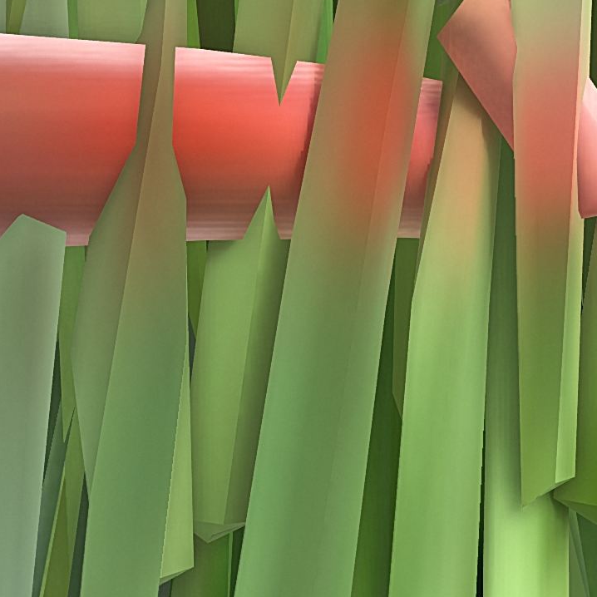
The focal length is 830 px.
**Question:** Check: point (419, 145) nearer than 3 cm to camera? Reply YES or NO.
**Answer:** NO.

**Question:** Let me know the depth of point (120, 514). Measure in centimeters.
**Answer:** 3.2 cm.

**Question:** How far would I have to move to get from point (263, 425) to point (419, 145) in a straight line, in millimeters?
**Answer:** 16 mm.

